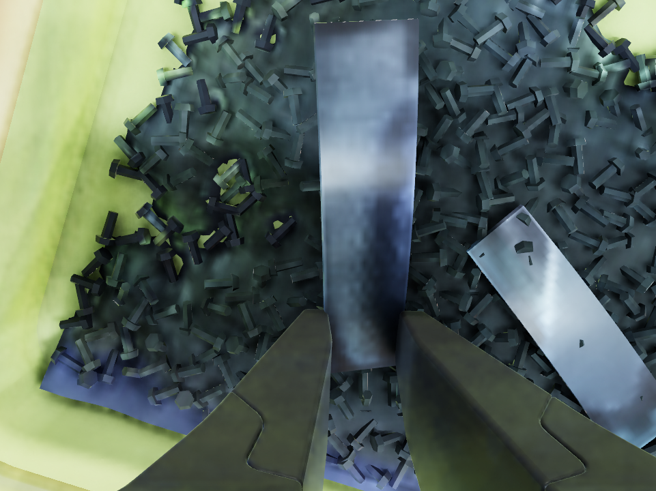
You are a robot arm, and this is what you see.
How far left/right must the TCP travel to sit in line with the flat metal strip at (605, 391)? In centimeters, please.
That's 5.1 centimeters right.
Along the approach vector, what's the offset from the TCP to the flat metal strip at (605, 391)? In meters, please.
The flat metal strip at (605, 391): 0.007 meters.
